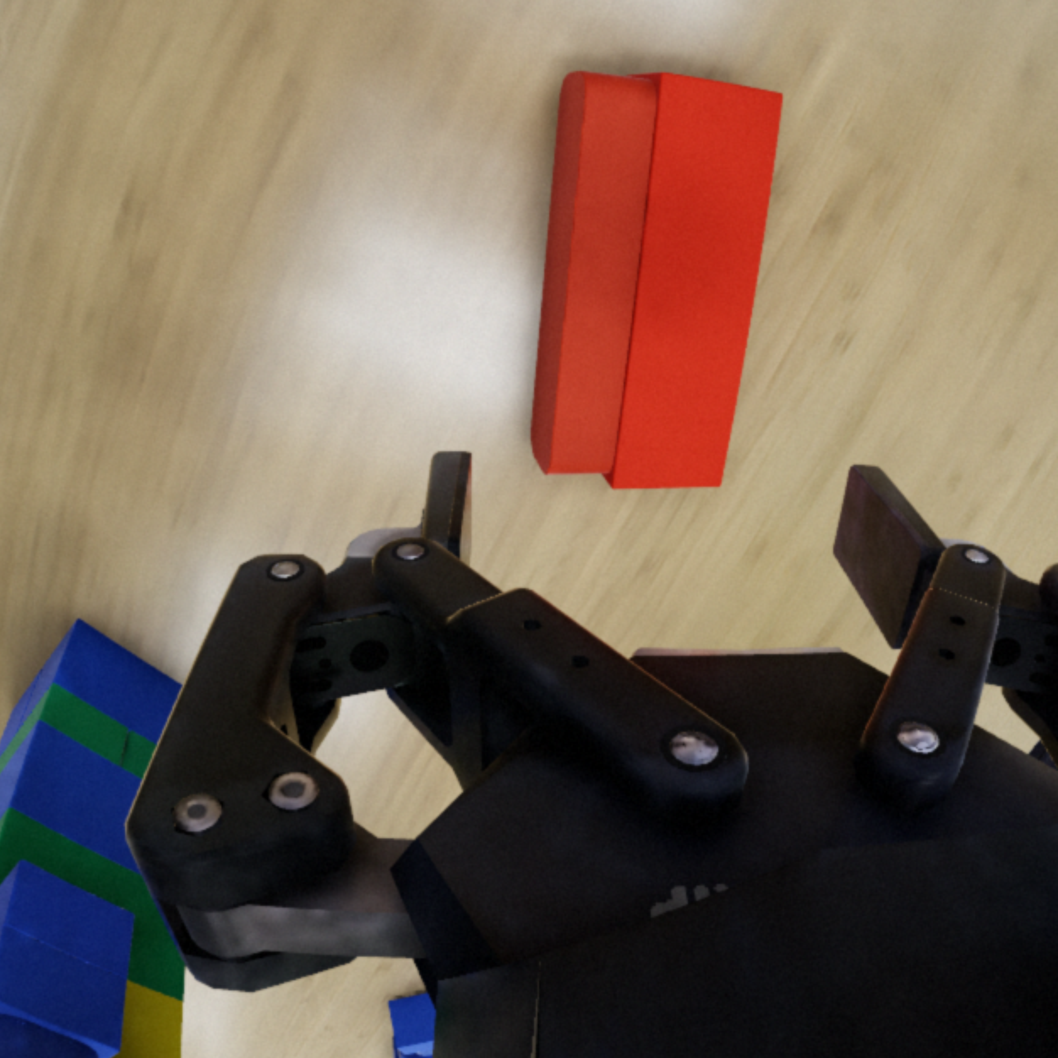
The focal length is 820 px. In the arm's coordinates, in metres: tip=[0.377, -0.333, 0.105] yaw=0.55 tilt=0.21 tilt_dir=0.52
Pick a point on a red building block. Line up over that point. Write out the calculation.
Red building block: at (614, 315)
Spot straight below the gripper: (573, 380)
Error right in the image ≈ 0.011 m
Error up in the image ≈ 0.020 m
Image right, in the arm's axes = (cos(yaw), sin(yaw)) = (cos(0.55), sin(0.55)) = (0.853, 0.523)
Image up, in the arm's axes = (-sin(yaw), cos(yaw)) = (-0.523, 0.853)
Move = error right * image right + error up * image up = 0.011 * (0.853, 0.523) + 0.020 * (-0.523, 0.853) = (-0.001, 0.023) m
Target = tip + move = (0.377, -0.333) + (-0.001, 0.023) = (0.376, -0.310) m
Length of the move = sqrt((-0.001)^2 + 0.023^2) = 0.023 m
Lined up to begin with (within 0.02 m)? 0.023 >= 0.02, so no
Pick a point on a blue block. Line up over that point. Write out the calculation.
Blue block: at (151, 692)
Spot straight below the gripper: (573, 380)
Error right in the image ≈ -0.149 m
Error up in the image ≈ -0.113 m
Image right, in the arm's axes = (cos(yaw), sin(yaw)) = (cos(0.55), sin(0.55)) = (0.853, 0.523)
Image up, in the arm's axes = (-sin(yaw), cos(yaw)) = (-0.523, 0.853)
Move = error right * image right + error up * image up = -0.149 * (0.853, 0.523) + (-0.113) * (-0.523, 0.853) = (-0.068, -0.174) m
Target = tip + move = (0.377, -0.333) + (-0.068, -0.174) = (0.309, -0.507) m
Length of the move = sqrt((-0.068)^2 + (-0.174)^2) = 0.187 m
Lined up to begin with (within 0.02 m)? 0.187 >= 0.02, so no
